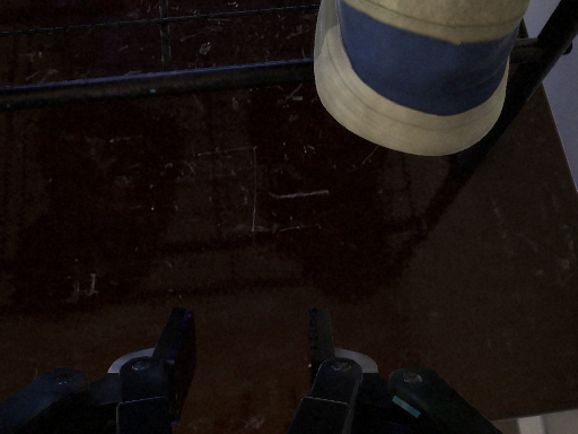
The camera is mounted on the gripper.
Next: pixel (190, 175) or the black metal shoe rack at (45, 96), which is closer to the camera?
Looking at pixel (190, 175) and the black metal shoe rack at (45, 96), the camera sits closer to the black metal shoe rack at (45, 96).

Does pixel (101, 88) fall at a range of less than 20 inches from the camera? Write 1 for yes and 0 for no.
1

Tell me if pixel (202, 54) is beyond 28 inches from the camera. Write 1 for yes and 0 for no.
0

